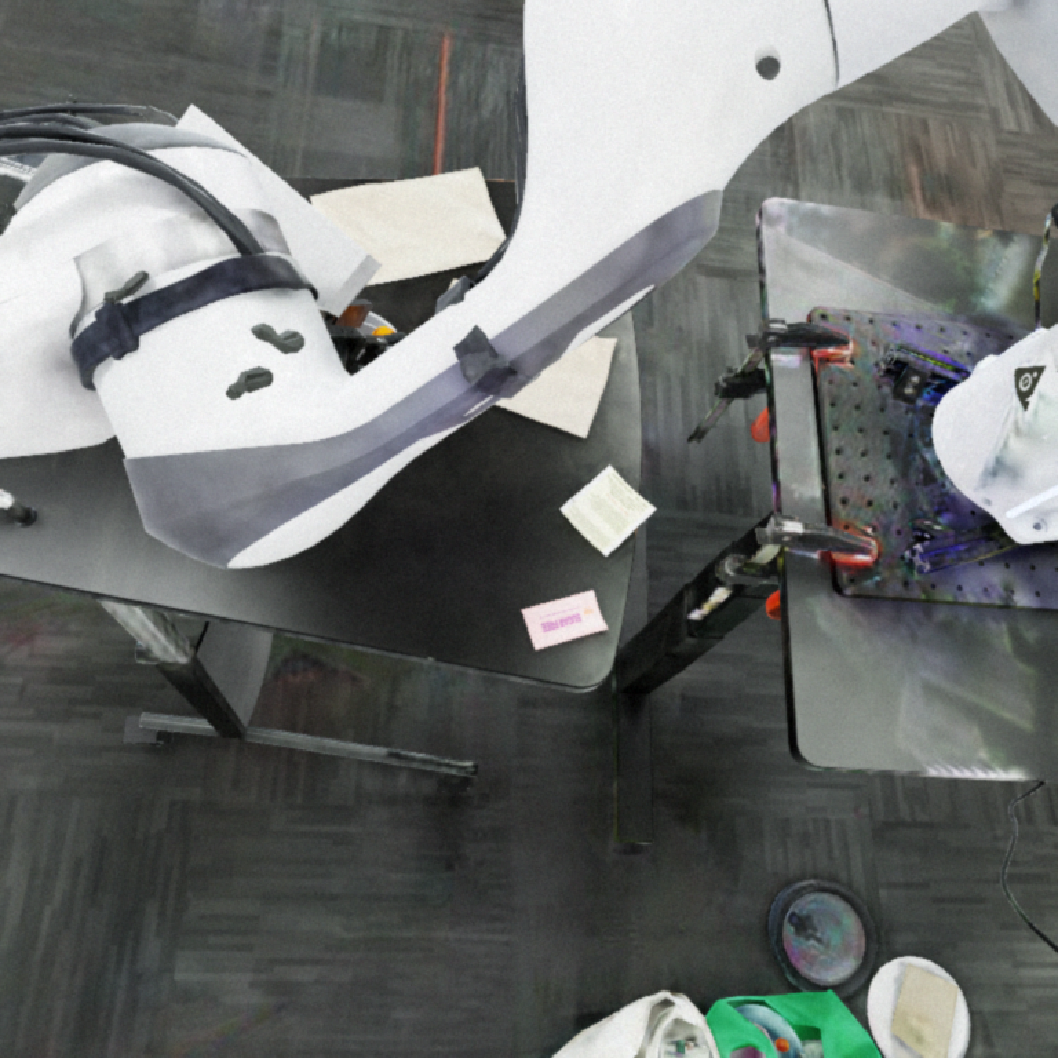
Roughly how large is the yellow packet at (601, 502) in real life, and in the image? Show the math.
Actual size ≈ 5.6 cm
Edge pixels: (585, 486), (630, 533)
Size in the image = √((630 - 585)² + (533 - 486)²) = 65 px
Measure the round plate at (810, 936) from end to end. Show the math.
Actual size ≈ 15.1 cm
Edge pixels: (795, 967), (853, 909)
Size in the image = √((853 - 795)² + (967 - 909)²) = 82 px
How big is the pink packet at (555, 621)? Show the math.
Actual size ≈ 6.2 cm
Edge pixels: (527, 630), (599, 608)
Size in the image = √((599 - 527)² + (630 - 608)²) = 75 px
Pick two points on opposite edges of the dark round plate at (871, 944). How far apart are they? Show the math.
Actual size ≈ 20.4 cm
Edge pixels: (767, 926), (877, 946)
Size in the image = √((877 - 767)² + (946 - 926)²) = 112 px
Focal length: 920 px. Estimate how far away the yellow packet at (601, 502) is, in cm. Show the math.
Depth = focal length · actual size / size in the image = 920 · 5.6 / 65 = 79.3 cm
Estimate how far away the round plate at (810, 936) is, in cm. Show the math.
Depth = focal length · actual size / size in the image = 920 · 15.1 / 82 = 169.4 cm
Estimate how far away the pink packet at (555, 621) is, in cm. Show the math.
Depth = focal length · actual size / size in the image = 920 · 6.2 / 75 = 76.1 cm
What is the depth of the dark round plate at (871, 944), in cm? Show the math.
Depth = focal length · actual size / size in the image = 920 · 20.4 / 112 = 167.6 cm
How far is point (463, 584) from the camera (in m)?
0.743
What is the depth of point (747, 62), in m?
0.282
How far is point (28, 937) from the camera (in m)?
1.449
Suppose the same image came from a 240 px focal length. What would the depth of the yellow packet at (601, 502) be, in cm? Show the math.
Depth = focal length · actual size / size in the image = 240 · 5.6 / 65 = 20.7 cm
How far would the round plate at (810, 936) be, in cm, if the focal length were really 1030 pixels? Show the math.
Depth = focal length · actual size / size in the image = 1030 · 15.1 / 82 = 189.7 cm
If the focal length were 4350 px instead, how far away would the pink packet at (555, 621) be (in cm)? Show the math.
Depth = focal length · actual size / size in the image = 4350 · 6.2 / 75 = 359.6 cm
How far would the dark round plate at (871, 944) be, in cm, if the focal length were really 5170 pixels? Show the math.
Depth = focal length · actual size / size in the image = 5170 · 20.4 / 112 = 941.7 cm
